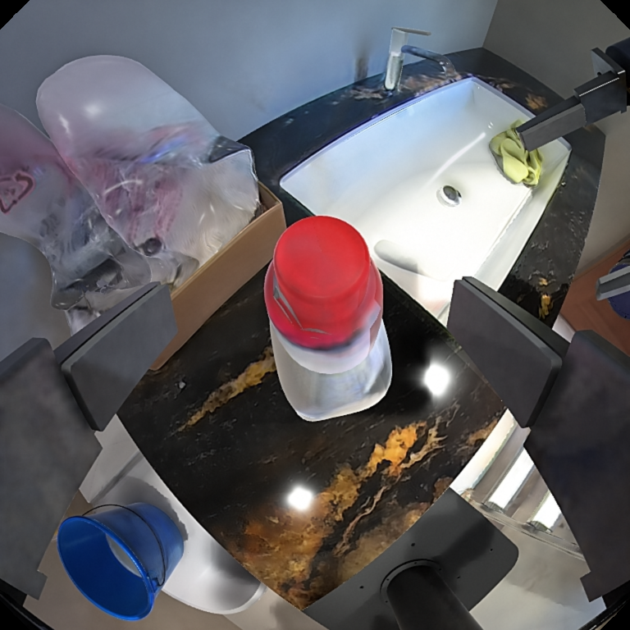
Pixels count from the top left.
| range to the blue bucket at [128, 547] (centimetres) | 34.8 |
| camera-to-white bottle at [300, 382] distance (centimetres) | 10.9 |
| pixel [441, 186] depth (centimetres) | 55.6 |
| the red bottle cap at [339, 262] distance from lens (centimetres) | 6.5 |
| distance camera to pixel [409, 287] (centimetres) | 48.4 |
| depth of pixel [398, 163] (centimetres) | 52.6 |
